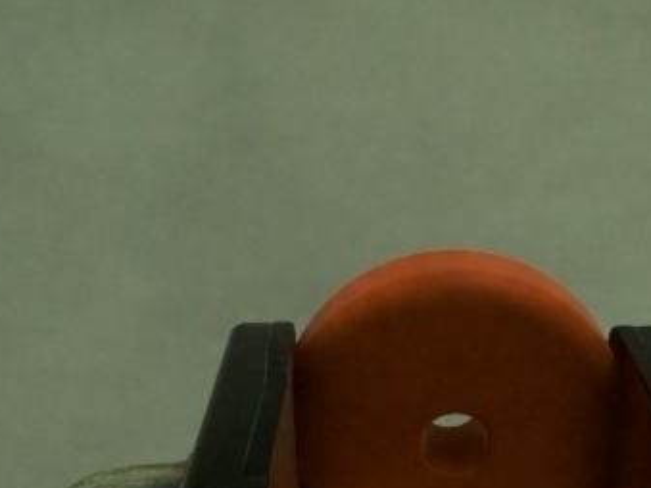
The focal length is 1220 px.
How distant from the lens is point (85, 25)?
0.842ft

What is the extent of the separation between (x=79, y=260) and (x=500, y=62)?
10.3 cm

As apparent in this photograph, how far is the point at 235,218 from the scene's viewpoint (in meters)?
0.270

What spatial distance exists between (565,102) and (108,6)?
0.098 metres

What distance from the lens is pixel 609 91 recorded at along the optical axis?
0.843ft

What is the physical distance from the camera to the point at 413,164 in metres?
0.264

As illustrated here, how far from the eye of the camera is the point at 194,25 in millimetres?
256

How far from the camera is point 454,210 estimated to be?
0.267 m

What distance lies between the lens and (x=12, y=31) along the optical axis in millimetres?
258

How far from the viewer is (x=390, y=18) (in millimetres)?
253

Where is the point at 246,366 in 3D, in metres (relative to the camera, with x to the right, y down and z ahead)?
(-0.008, 0.012, 0.117)

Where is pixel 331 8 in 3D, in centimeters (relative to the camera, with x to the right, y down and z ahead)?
(0.1, -4.9, 25.3)

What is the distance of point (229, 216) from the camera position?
0.885ft

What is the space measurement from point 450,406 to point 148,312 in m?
0.163

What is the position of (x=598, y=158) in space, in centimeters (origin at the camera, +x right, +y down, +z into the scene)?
(5.9, -1.9, 26.2)
